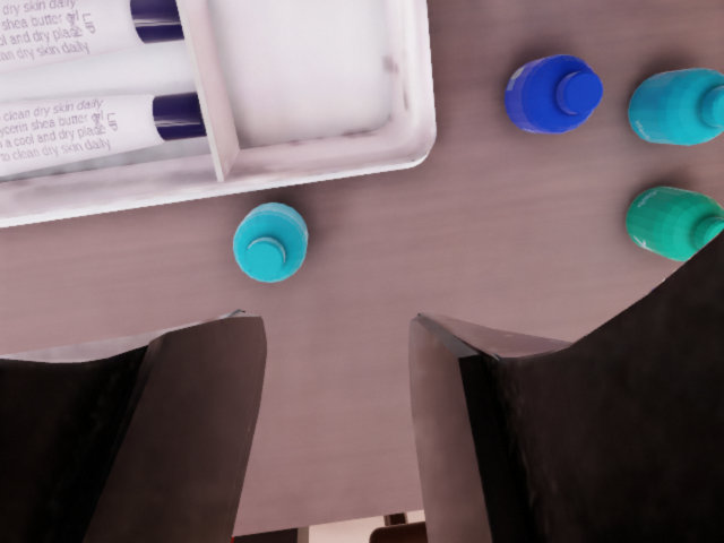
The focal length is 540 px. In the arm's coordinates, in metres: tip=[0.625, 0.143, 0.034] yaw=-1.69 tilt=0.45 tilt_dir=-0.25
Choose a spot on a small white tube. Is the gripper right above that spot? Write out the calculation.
Small white tube: at (39, 135)
Going straight down, the gripper lands at: (328, 214)
Error right in the image ~ -0.099 m
Error up in the image ~ 0.030 m
Image right, in the arm's axes = (cos(yaw), sin(yaw)) = (cos(-1.69), sin(-1.69)) = (-0.119, -0.993)
Image up, in the arm's axes = (-sin(yaw), cos(yaw)) = (0.993, -0.119)
Move = error right * image right + error up * image up = -0.099 * (-0.119, -0.993) + 0.030 * (0.993, -0.119) = (0.042, 0.095) m
Target = tip + move = (0.625, 0.143) + (0.042, 0.095) = (0.667, 0.238) m
Distance to move = sqrt(0.042**2 + 0.095**2) = 0.104 m
Lined up (within 0.02 m)? 0.104 >= 0.02, so no
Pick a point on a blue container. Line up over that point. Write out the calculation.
Blue container: at (527, 93)
Going straight down, the gripper lands at: (328, 214)
Error right in the image ~ 0.068 m
Error up in the image ~ 0.045 m
Image right, in the arm's axes = (cos(yaw), sin(yaw)) = (cos(-1.69), sin(-1.69)) = (-0.119, -0.993)
Image up, in the arm's axes = (-sin(yaw), cos(yaw)) = (0.993, -0.119)
Move = error right * image right + error up * image up = 0.068 * (-0.119, -0.993) + 0.045 * (0.993, -0.119) = (0.037, -0.073) m
Target = tip + move = (0.625, 0.143) + (0.037, -0.073) = (0.662, 0.070) m
Distance to move = sqrt(0.037**2 + (-0.073)**2) = 0.082 m
Lined up already (within 0.02 m)? 0.082 >= 0.02, so no
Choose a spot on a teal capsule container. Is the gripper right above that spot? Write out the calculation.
Teal capsule container: at (680, 103)
Going straight down, the gripper lands at: (328, 214)
Error right in the image ~ 0.120 m
Error up in the image ~ 0.043 m
Image right, in the arm's axes = (cos(yaw), sin(yaw)) = (cos(-1.69), sin(-1.69)) = (-0.119, -0.993)
Image up, in the arm's axes = (-sin(yaw), cos(yaw)) = (0.993, -0.119)
Move = error right * image right + error up * image up = 0.120 * (-0.119, -0.993) + 0.043 * (0.993, -0.119) = (0.028, -0.124) m
Target = tip + move = (0.625, 0.143) + (0.028, -0.124) = (0.653, 0.019) m
Distance to move = sqrt(0.028**2 + (-0.124)**2) = 0.127 m
Lined up (within 0.02 m)? 0.127 >= 0.02, so no
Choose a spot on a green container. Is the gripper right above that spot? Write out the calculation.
Green container: at (678, 217)
Going straight down, the gripper lands at: (328, 214)
Error right in the image ~ 0.126 m
Error up in the image ~ 0.003 m
Image right, in the arm's axes = (cos(yaw), sin(yaw)) = (cos(-1.69), sin(-1.69)) = (-0.119, -0.993)
Image up, in the arm's axes = (-sin(yaw), cos(yaw)) = (0.993, -0.119)
Move = error right * image right + error up * image up = 0.126 * (-0.119, -0.993) + 0.003 * (0.993, -0.119) = (-0.012, -0.125) m
Target = tip + move = (0.625, 0.143) + (-0.012, -0.125) = (0.613, 0.018) m
Distance to move = sqrt((-0.012)**2 + (-0.125)**2) = 0.126 m
Lined up (within 0.02 m)? 0.126 >= 0.02, so no
